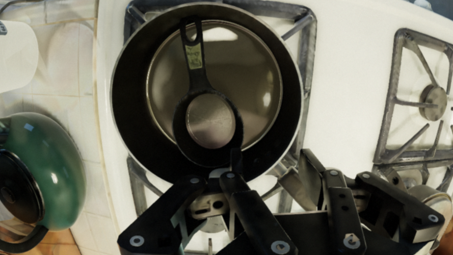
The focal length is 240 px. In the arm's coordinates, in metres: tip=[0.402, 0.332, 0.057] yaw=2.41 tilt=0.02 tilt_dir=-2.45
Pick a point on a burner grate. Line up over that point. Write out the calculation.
Burner grate: at (433, 43)
Going straight down, the gripper lands at: (254, 116)
Offset right in the picture ≈ 0.312 m
Offset up in the picture ≈ 0.127 m
Picture right, in the arm's axes = (cos(yaw), sin(yaw)) = (cos(2.41), sin(2.41)) = (-0.744, 0.668)
Picture up, in the arm's axes = (-sin(yaw), cos(yaw)) = (-0.668, -0.744)
Move = offset right · picture right + offset up · picture up = 0.312 · (-0.744, 0.668) + 0.127 · (-0.668, -0.744) = (-0.317, 0.114) m
Goal = tip + move = (0.402, 0.332) + (-0.317, 0.114) = (0.085, 0.446) m
Distance to move = √((-0.317)² + 0.114²) = 0.337 m
Already lined up (within 0.02 m)? 0.337 ≥ 0.02, so no
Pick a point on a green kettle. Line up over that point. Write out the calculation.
Green kettle: at (57, 186)
Going straight down, the gripper lands at: (254, 116)
Offset right in the picture ≈ -0.272 m
Offset up in the picture ≈ -0.095 m
Picture right, in the arm's axes = (cos(yaw), sin(yaw)) = (cos(2.41), sin(2.41)) = (-0.744, 0.668)
Picture up, in the arm's axes = (-sin(yaw), cos(yaw)) = (-0.668, -0.744)
Move = offset right · picture right + offset up · picture up = -0.272 · (-0.744, 0.668) + (-0.095) · (-0.668, -0.744) = (0.266, -0.111) m
Goal = tip + move = (0.402, 0.332) + (0.266, -0.111) = (0.668, 0.221) m
Distance to move = √(0.266² + (-0.111)²) = 0.288 m
Already lined up (within 0.02 m)? 0.288 ≥ 0.02, so no
